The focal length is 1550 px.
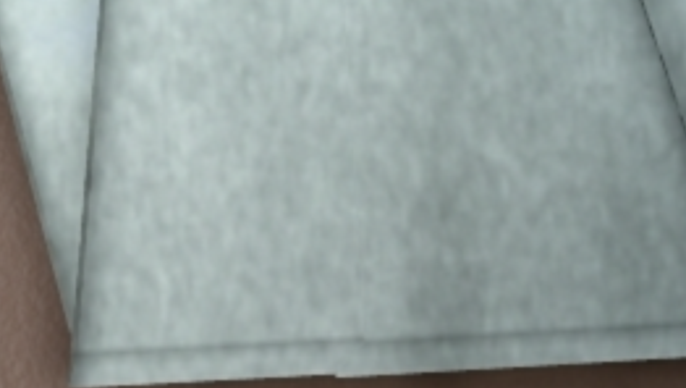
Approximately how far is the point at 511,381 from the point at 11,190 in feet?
0.32

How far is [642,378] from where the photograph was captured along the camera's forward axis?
0.29 metres

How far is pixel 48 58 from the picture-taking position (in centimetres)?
27.9

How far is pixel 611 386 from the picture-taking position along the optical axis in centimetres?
29.2

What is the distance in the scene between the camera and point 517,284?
28.2 cm

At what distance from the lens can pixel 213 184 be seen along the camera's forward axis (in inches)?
10.90

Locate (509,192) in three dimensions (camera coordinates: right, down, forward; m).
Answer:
(0.030, 0.000, 0.283)

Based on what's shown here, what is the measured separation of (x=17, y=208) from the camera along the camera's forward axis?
0.924 feet

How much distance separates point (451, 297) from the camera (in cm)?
28.0

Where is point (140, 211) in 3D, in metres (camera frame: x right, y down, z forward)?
(-0.036, 0.003, 0.275)

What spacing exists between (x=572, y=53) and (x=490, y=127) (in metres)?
0.02

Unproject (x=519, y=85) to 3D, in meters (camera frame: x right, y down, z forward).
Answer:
(0.032, -0.020, 0.285)

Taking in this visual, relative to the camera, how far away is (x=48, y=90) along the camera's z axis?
0.28 meters

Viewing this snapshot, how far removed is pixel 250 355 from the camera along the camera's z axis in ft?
0.91
